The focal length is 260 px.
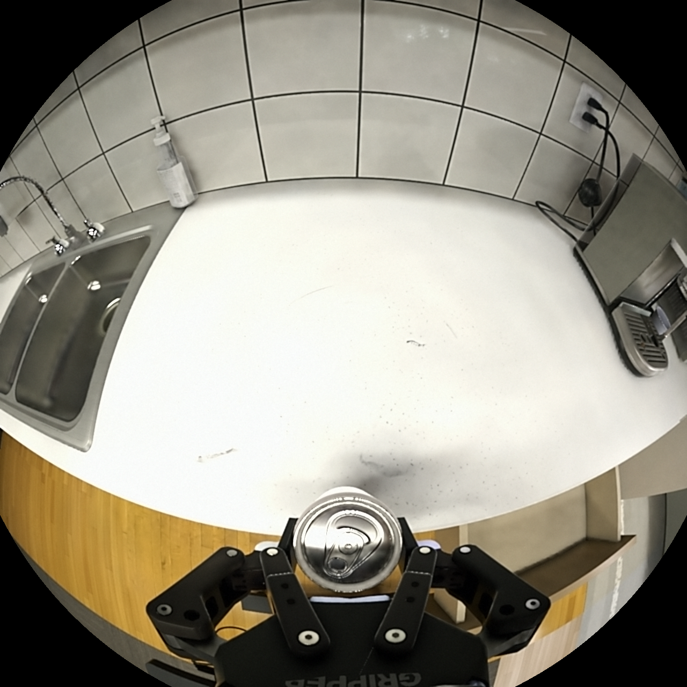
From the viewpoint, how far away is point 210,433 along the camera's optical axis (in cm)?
25.5

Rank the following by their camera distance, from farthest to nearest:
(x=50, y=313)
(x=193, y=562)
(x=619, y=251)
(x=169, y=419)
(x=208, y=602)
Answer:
(x=193, y=562) > (x=50, y=313) > (x=619, y=251) > (x=169, y=419) > (x=208, y=602)

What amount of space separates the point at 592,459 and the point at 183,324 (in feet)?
1.998

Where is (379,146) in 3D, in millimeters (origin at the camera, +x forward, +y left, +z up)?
(435, -74, 404)

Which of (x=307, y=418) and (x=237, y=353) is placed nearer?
(x=307, y=418)

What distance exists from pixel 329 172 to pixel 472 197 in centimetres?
33.1

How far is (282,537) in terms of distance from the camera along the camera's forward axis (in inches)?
4.35

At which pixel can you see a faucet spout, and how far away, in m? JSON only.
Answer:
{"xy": [66, 227], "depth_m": 0.389}

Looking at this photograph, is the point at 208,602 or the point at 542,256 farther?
the point at 542,256

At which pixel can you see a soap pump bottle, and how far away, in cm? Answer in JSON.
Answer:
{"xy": [175, 184], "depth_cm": 41.1}

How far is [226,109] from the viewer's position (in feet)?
1.095

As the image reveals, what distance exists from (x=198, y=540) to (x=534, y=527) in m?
1.223

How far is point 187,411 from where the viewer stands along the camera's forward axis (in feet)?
0.872

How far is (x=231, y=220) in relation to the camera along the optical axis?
1.425 feet

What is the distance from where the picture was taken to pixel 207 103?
31.3 centimetres

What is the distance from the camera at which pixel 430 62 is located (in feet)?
0.851

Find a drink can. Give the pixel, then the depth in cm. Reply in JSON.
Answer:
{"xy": [357, 560], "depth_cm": 10.0}

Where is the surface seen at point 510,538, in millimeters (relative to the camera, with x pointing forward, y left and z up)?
(313, -297, -346)

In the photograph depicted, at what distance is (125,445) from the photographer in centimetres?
23.8

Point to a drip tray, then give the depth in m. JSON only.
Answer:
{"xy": [640, 359], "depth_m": 0.250}

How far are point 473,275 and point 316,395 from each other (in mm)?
296
